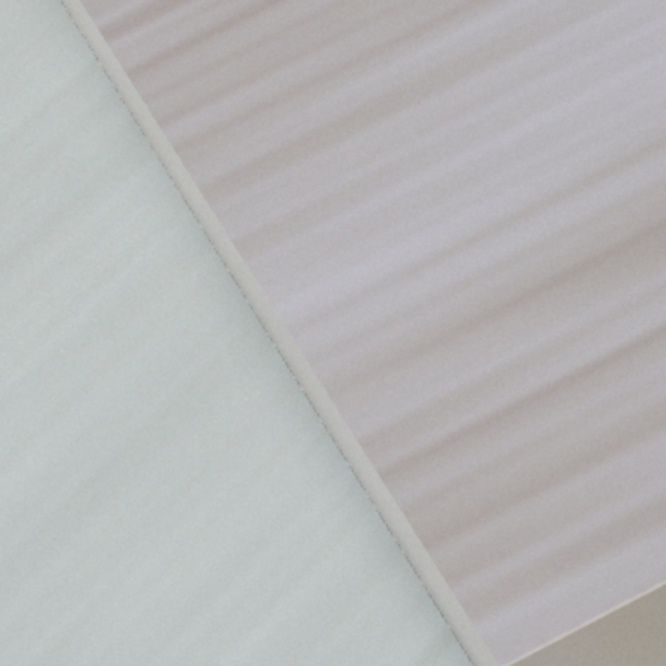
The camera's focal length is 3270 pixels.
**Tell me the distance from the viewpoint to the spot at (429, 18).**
31.9 centimeters

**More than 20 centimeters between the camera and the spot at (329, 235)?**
yes

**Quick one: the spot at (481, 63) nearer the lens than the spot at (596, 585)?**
no

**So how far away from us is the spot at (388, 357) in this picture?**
28.7 centimeters

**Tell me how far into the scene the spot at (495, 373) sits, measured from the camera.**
28.1 centimeters

